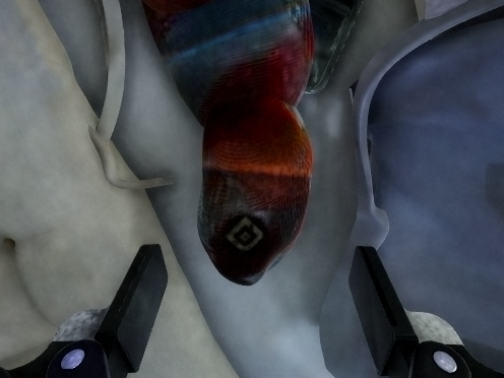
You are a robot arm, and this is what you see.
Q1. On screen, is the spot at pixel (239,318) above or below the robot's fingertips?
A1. below

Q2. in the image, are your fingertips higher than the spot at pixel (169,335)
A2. yes

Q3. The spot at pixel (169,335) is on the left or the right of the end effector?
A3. left

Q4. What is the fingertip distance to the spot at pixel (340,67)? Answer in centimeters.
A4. 11.9 centimetres

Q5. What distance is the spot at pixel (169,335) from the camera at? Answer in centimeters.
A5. 16.6 centimetres

